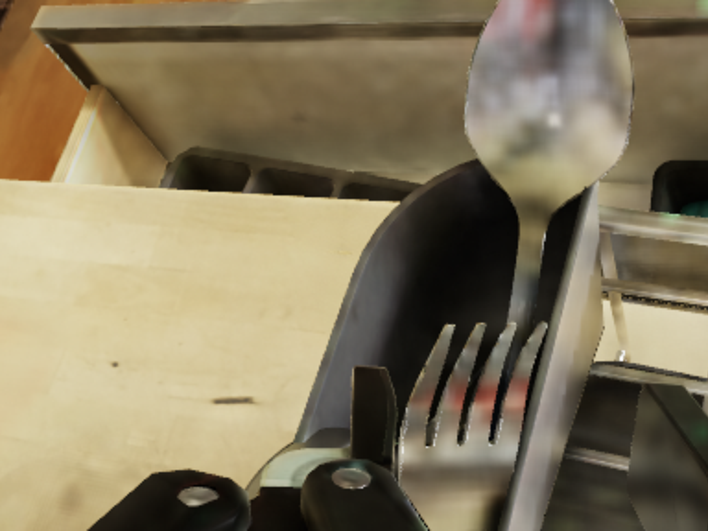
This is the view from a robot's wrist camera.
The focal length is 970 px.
I want the depth gap: how far behind the spot at pixel <633, 517> is the spot at pixel <129, 135>? No need to be exact.
Answer: 16 inches
Guess how far the dish drying rack near <660, 266> is from the lens. No need to be exact.
Answer: 12 inches
Distance of the silver fork near <456, 478> from the lens? No need to be exact.
Answer: 8 inches
Estimate the distance between the camera and the spot at pixel <161, 85>. No need to be exact.
Answer: 27 inches
Give the 3D distance separating the dish drying rack near <660, 266> and the silver fork near <456, 478>. No need to be exact.
Answer: 5 inches
Give the depth of the spot at pixel <696, 129> relative to the camera. No need to be exact.
Answer: 22 inches
